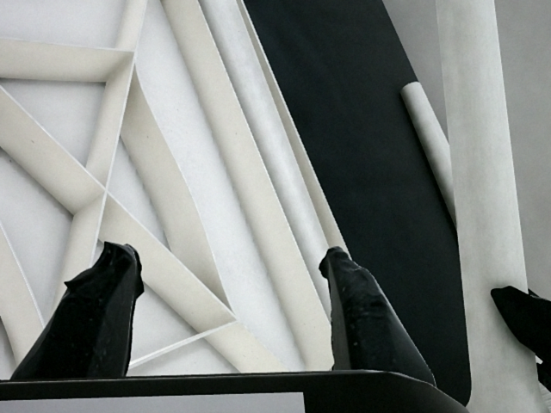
**In this image, which is closer: the point at (421, 200) or the point at (67, 196)?**
point at (67, 196)

**Depth reading at the point at (164, 149)? In inches, please. Just the number.**
12.7

**Camera distance of the point at (229, 40)? In inches, please. Just the number.**
16.0

**Report the depth value at the point at (392, 132). In inches, please. Just the number.**
25.4

**How far back from the lens is the point at (127, 57)? In inches, please. Just the number.**
13.1

**how far away is the point at (229, 40) from the point at (164, 149)
In inches, please. Just the number.**
5.1

**Let me check the distance from the point at (421, 200) to the point at (127, 57). In inches, please. Just the number.**
16.1

